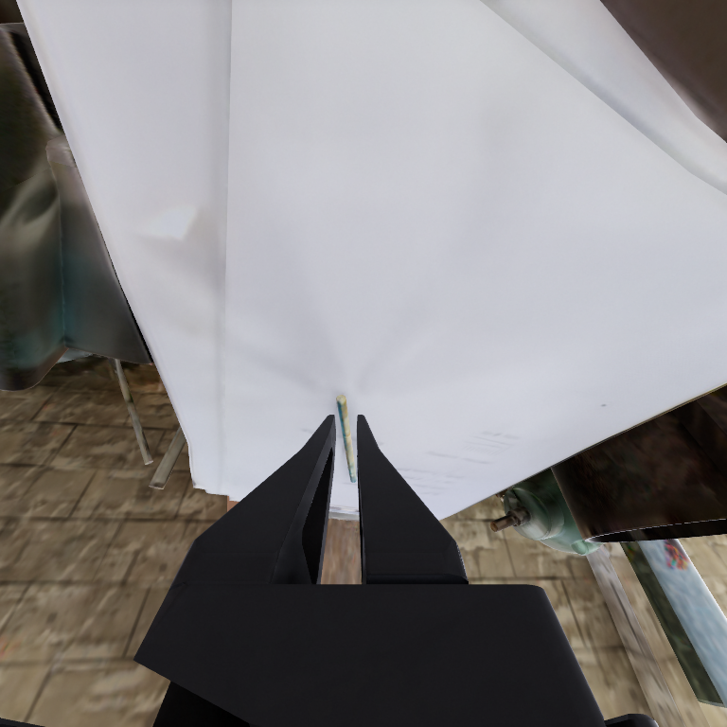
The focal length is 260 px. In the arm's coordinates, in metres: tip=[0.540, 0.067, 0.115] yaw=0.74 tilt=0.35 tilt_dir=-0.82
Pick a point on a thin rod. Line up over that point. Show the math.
Thin rod: at (346, 436)
Where the gripper would land: (347, 398)
Error right in the image ≈ -0.003 m
Error up in the image ≈ -0.030 m
Image right, in the arm's axes = (cos(yaw), sin(yaw)) = (cos(0.74), sin(0.74)) = (0.738, 0.674)
Image up, in the arm's axes = (-sin(yaw), cos(yaw)) = (-0.674, 0.738)
Move = error right × image right + error up × image up = -0.003 × (0.738, 0.674) + (-0.030) × (-0.674, 0.738) = (0.018, -0.024) m
New position = tip + move = (0.540, 0.067) + (0.018, -0.024) = (0.558, 0.043) m
Distance to move = √(0.018² + (-0.024)²) = 0.030 m
Lined up before the move (within 0.02 m)? 0.030 ≥ 0.02, so no
